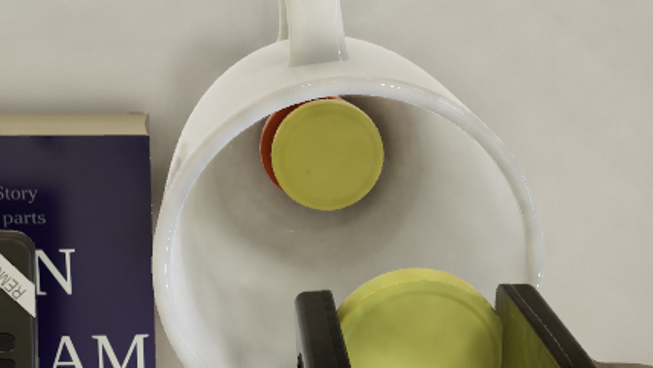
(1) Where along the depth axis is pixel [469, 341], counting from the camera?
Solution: 6.6 inches.
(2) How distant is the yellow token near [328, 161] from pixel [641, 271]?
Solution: 4.6 inches.
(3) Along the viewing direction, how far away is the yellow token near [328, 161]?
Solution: 10.9 inches.
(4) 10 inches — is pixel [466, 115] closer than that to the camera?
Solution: Yes.
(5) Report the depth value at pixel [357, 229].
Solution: 11.5 inches.
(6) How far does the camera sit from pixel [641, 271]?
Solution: 12.5 inches.
